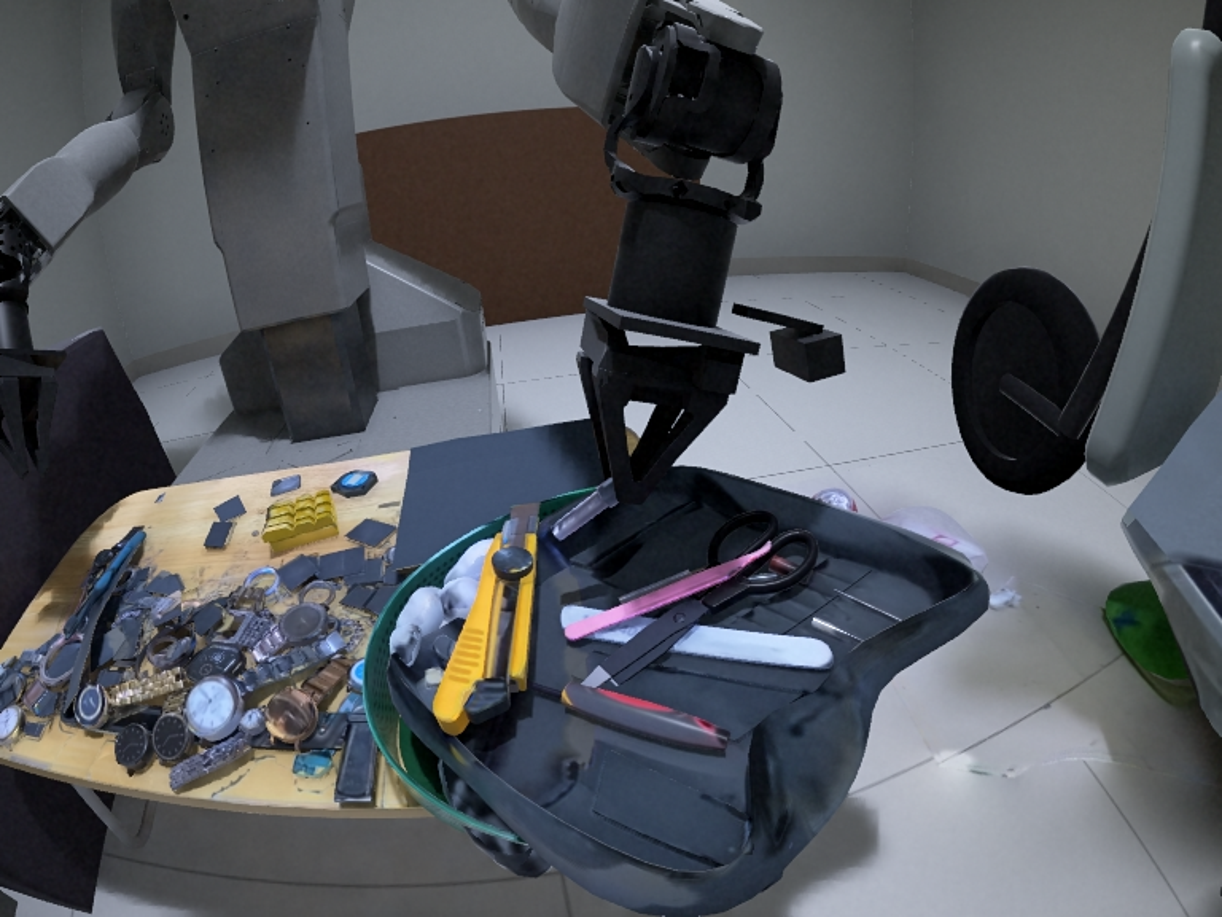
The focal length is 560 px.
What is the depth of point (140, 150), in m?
0.483
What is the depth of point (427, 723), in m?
0.233
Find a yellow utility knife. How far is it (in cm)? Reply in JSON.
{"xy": [509, 564], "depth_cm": 31.0}
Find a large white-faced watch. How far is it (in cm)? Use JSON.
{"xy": [218, 706], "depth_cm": 27.8}
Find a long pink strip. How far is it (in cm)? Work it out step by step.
Location: (681, 588)
Edge pixels: (565, 636), (768, 552)
Apparent size = √((768 − 565)² + (636 − 552)²) = 220 px
True size ≈ 12.5 cm
Distance = focal length × true size / apparent size = 560 × 12.5 / 220 = 31.8 cm
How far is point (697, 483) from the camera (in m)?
0.380
